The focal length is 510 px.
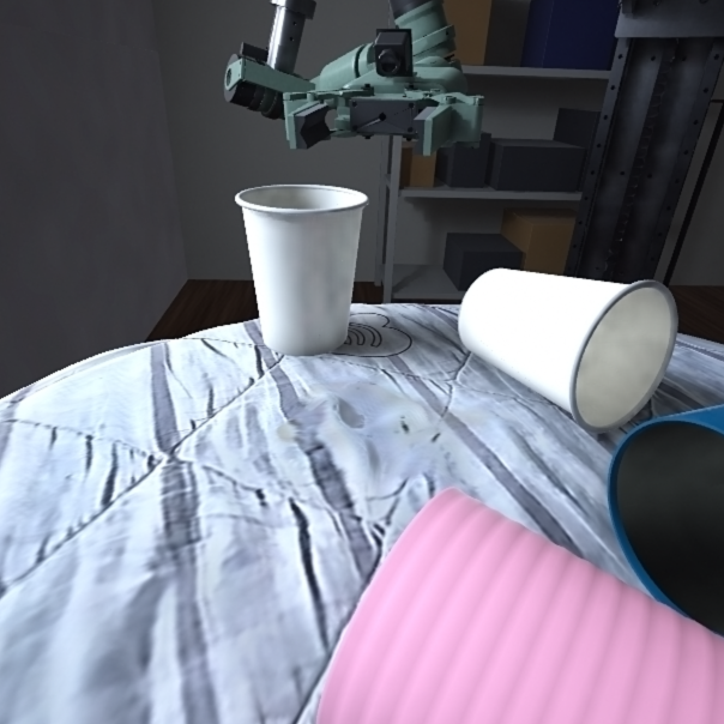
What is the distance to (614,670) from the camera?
83mm

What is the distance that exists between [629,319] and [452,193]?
6.056ft

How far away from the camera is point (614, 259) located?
86.5 cm

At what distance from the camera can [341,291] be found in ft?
0.923

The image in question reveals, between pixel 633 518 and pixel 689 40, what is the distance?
0.840 metres

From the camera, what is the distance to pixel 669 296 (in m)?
0.228

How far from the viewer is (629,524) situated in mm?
176

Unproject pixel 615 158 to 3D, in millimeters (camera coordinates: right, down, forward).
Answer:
(410, -329, 832)

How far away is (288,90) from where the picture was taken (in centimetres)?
75.9

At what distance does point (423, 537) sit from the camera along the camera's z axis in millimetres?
100

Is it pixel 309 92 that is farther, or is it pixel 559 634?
pixel 309 92

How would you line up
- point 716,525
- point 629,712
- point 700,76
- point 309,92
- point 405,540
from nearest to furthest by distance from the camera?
point 629,712, point 405,540, point 716,525, point 309,92, point 700,76

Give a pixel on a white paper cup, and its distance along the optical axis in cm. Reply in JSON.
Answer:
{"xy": [580, 343], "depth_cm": 20.8}

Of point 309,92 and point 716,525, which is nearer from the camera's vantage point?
point 716,525

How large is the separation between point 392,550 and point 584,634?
35mm

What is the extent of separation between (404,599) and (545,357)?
160 millimetres

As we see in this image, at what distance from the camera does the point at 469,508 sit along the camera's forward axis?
0.110 meters

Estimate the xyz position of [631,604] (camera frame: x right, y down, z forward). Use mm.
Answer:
(49, 44, 94)
